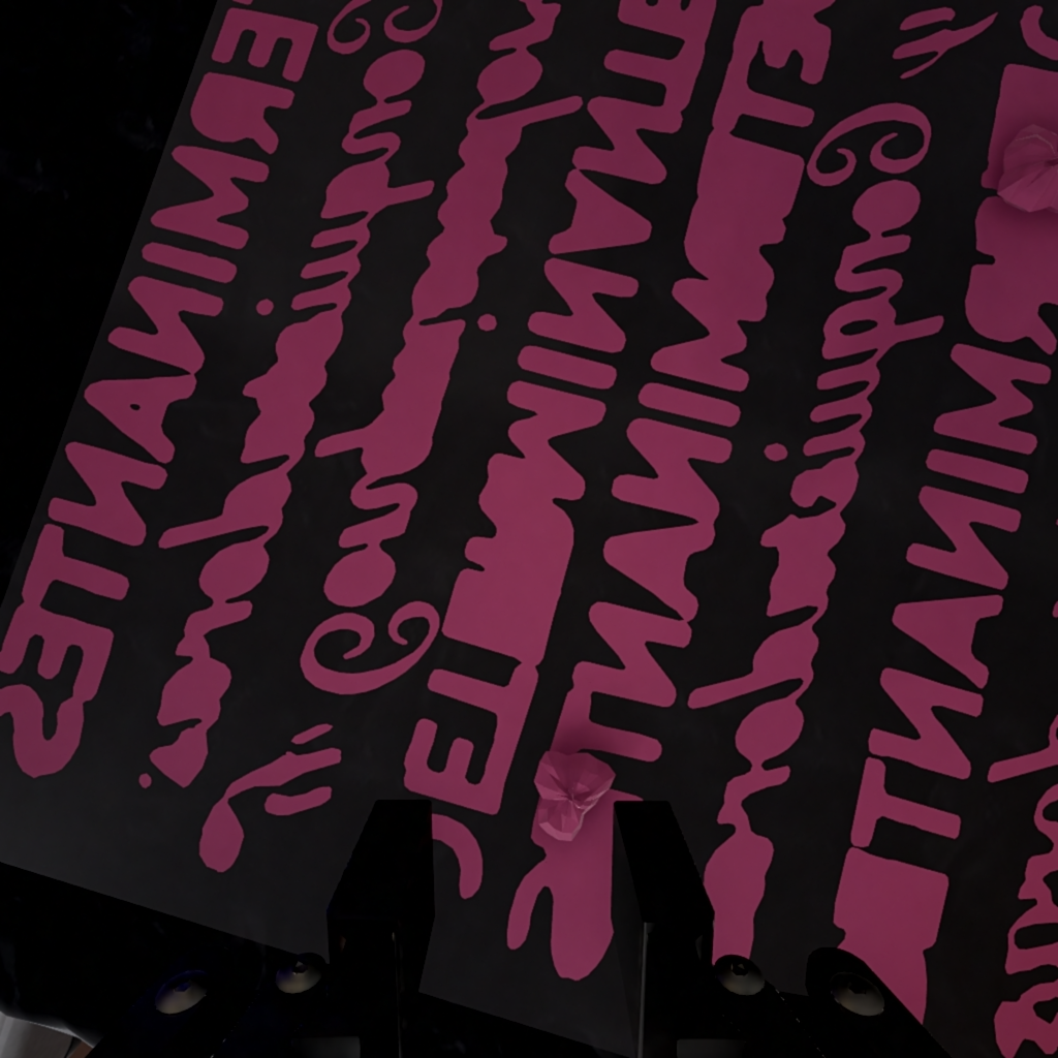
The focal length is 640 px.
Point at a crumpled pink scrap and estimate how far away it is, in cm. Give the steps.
Pixel: (568, 777)
Edges: (540, 825), (588, 753)
Apparent span = √((588 − 540)² + (825 − 753)²) = 87 px
Real span ≈ 1.6 cm
Distance from the camera = focal length × real span / apparent span = 640 × 1.6 / 87 = 11.8 cm
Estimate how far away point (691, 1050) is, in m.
0.053
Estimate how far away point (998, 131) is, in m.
0.141
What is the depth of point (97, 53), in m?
0.148
